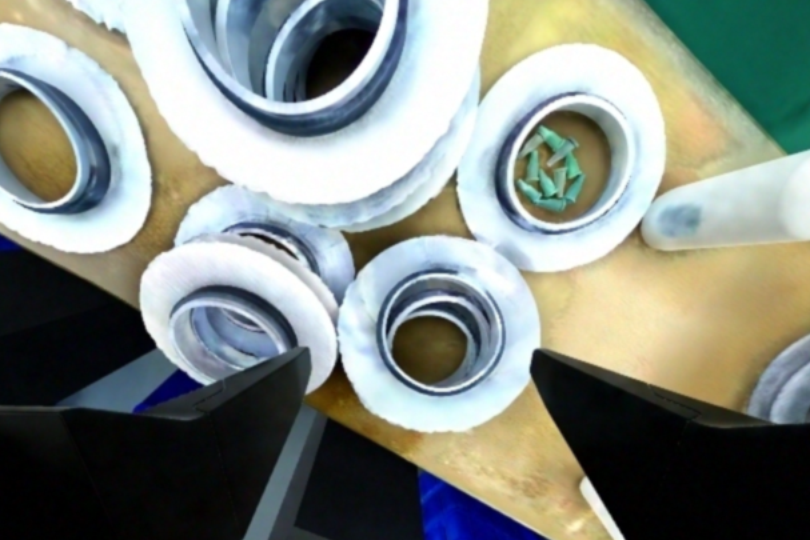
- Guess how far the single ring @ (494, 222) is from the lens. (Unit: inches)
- 6.5 in
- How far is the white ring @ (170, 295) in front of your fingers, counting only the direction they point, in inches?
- 1.9 in
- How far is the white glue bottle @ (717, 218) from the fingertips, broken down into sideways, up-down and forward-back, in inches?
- Right 5.3 in; up 2.0 in; forward 1.6 in
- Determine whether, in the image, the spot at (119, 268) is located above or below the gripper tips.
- Above
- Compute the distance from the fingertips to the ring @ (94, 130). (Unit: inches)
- 8.2 in
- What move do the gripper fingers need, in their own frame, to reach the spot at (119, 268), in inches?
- Left 7.2 in; up 0.8 in; forward 3.1 in
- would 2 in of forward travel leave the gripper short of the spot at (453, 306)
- Yes
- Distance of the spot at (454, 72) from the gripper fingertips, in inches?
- 3.8 in
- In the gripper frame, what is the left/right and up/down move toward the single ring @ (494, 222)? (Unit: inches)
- Right 1.9 in; up 1.9 in
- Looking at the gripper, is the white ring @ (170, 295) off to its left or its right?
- Left
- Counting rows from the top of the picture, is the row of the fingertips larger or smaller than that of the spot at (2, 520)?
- Smaller
